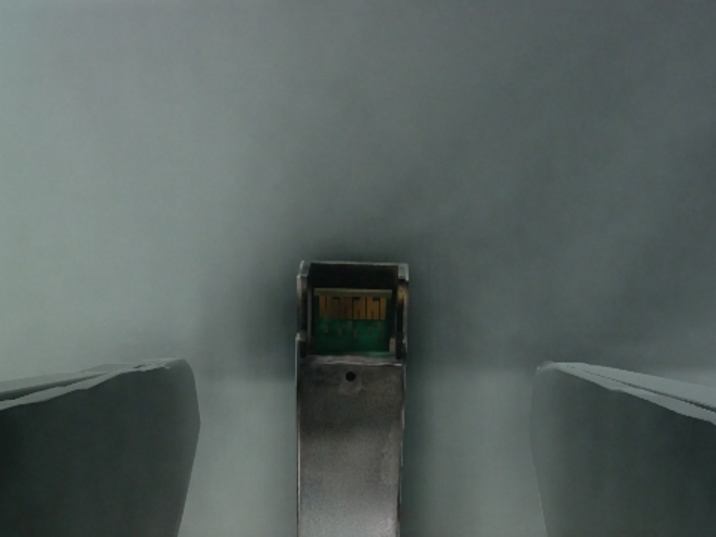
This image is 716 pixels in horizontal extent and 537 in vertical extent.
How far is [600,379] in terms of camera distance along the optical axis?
0.260 feet

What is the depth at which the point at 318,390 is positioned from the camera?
0.112m

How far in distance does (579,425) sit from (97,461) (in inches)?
1.67

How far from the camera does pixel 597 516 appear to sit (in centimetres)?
7.8

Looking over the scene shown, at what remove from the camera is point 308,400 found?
4.44 inches

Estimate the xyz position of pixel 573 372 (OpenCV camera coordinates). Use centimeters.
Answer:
(2.1, 1.0, 8.8)

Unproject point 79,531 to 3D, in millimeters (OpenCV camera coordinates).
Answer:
(-22, 21, 74)

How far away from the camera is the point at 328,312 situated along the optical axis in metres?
0.112

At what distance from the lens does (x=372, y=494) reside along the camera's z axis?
117 millimetres

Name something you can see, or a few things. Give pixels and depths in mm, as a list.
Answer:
- silver small module [355,339]: 113 mm

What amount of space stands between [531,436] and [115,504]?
50mm

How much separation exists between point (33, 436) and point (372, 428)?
2.17 inches

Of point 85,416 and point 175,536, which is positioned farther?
point 175,536

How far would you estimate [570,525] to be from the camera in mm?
89

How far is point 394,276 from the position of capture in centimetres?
11.5

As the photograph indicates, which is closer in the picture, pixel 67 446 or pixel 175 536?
pixel 67 446

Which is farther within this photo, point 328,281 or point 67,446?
point 328,281

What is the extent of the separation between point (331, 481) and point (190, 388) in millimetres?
22
